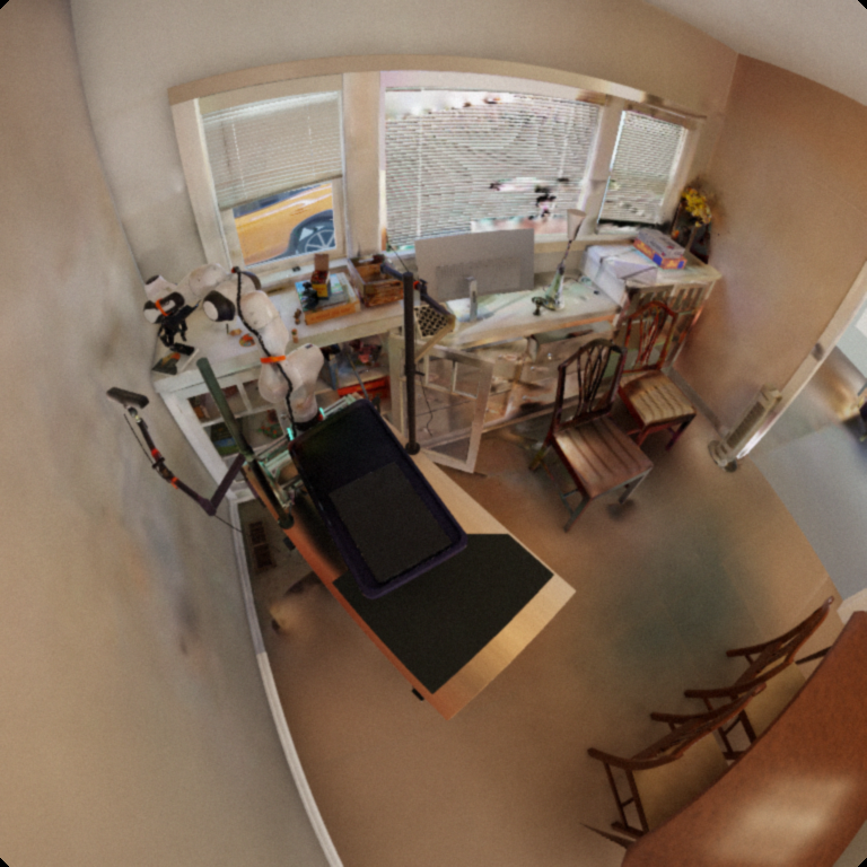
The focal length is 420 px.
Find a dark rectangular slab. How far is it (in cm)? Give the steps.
Location: (378, 516)
Endpoints: (353, 539), (422, 500)
Size in pixels = √((422 − 353)² + (539 − 500)²) = 79 px
Actual size ≈ 23.1 cm
Depth = focal length × actual size / size in pixels = 420 × 23.1 / 79 = 122.8 cm
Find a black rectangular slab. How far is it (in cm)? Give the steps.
Location: (356, 437)
Endpoints: (325, 525), (418, 469)
Size in pixels = √((418 − 325)² + (525 − 469)²) = 109 px
Actual size ≈ 33.2 cm
Depth = focal length × actual size / size in pixels = 420 × 33.2 / 109 = 127.9 cm
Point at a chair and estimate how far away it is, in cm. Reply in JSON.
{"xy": [568, 432], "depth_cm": 222.7}
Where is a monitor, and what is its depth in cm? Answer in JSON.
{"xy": [460, 282], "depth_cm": 203.4}
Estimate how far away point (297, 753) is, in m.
1.519
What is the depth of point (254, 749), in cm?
121.0
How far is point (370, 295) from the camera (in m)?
1.762
